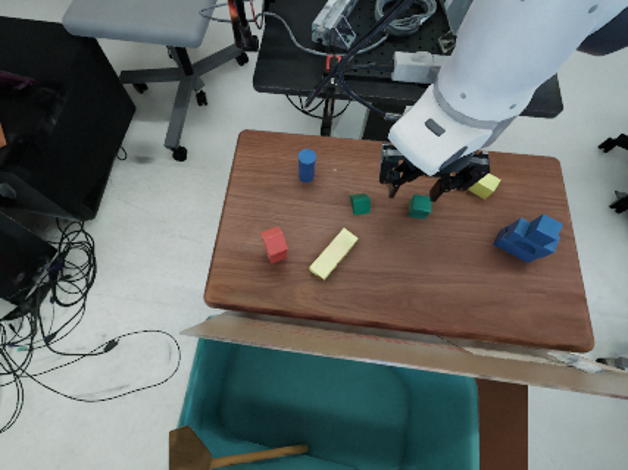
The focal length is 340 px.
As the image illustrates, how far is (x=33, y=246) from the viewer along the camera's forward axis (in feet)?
3.880

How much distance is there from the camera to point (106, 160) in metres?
1.401

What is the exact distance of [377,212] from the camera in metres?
0.601

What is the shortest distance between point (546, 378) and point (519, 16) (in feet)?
1.199

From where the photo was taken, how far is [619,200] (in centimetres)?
144.0

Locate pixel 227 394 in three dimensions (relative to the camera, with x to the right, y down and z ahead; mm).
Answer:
(-157, 288, 606)

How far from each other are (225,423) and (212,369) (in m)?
0.115

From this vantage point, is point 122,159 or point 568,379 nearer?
point 568,379

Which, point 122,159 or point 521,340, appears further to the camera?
point 122,159

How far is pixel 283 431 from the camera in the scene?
1.935 ft

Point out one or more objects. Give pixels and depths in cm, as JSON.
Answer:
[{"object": "coiled grey cable", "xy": [400, 28], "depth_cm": 68.4}, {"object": "chair", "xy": [184, 22], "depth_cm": 112.1}, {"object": "long yellow block", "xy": [321, 269], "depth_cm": 54.2}]

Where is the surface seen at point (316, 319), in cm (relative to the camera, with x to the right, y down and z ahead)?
(0.4, 13.2, 53.5)

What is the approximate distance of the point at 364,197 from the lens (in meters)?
0.590

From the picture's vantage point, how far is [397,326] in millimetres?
533

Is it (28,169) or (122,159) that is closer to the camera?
(28,169)

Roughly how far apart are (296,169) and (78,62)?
43.13 inches

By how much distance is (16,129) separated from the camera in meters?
1.026

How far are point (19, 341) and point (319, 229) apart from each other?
128.3cm
